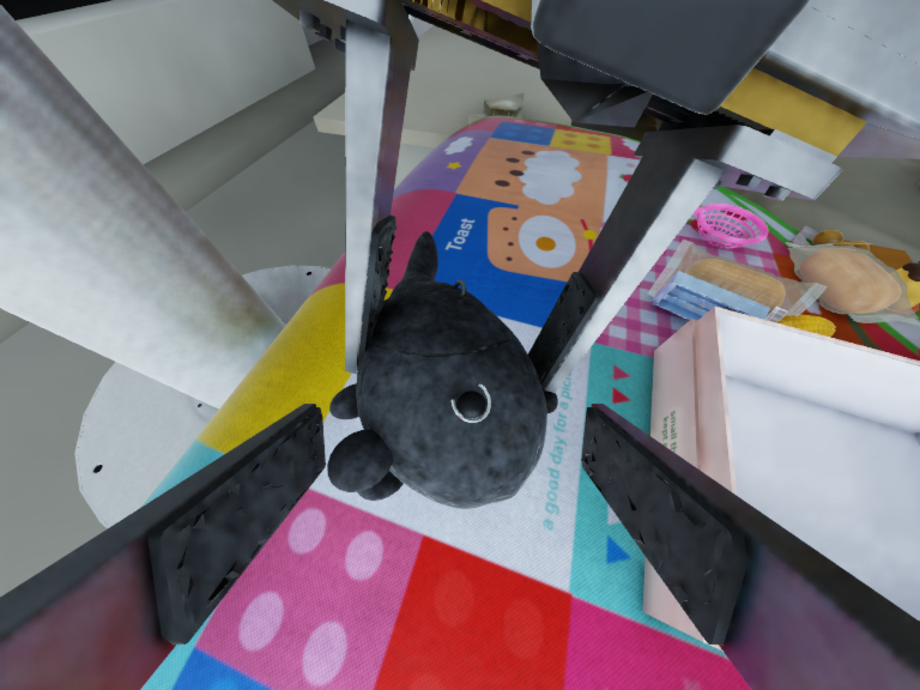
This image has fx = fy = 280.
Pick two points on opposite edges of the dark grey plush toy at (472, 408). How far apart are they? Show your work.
Actual size ≈ 6.5 cm
Opposite edges: (366, 351), (543, 446)
Size in pixels = √((543 − 366)² + (446 − 351)²) = 201 px
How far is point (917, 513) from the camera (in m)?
0.19
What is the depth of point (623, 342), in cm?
26.6
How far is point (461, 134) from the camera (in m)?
0.52
